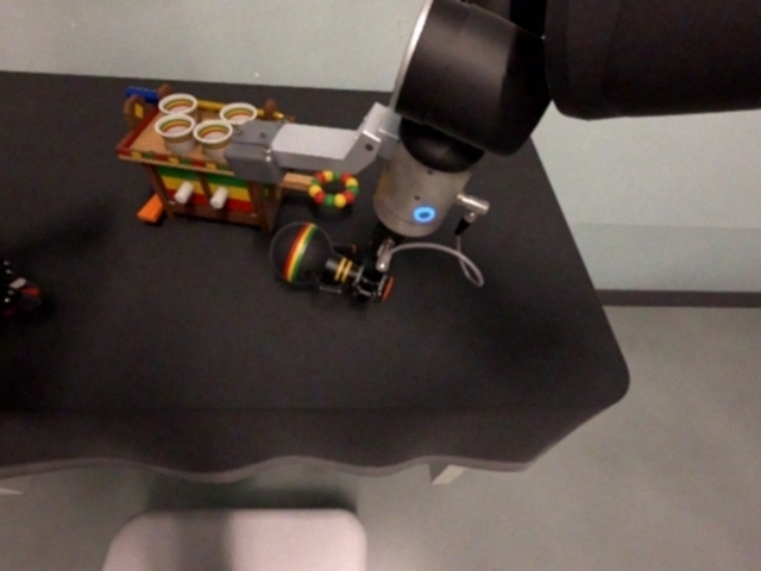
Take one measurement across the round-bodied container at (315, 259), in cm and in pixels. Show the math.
True size ≈ 6.0 cm
Edge pixels: (302, 284), (326, 234)
Apparent size = √((326 - 302)² + (284 - 234)²) = 55 px
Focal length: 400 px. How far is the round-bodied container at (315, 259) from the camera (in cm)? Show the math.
Depth = focal length × true size / apparent size = 400 × 6.0 / 55 = 43.6 cm
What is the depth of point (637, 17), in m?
0.131
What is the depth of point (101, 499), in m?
0.979
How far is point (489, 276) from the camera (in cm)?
51.2
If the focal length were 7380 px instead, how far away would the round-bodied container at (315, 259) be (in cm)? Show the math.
Depth = focal length × true size / apparent size = 7380 × 6.0 / 55 = 805.1 cm
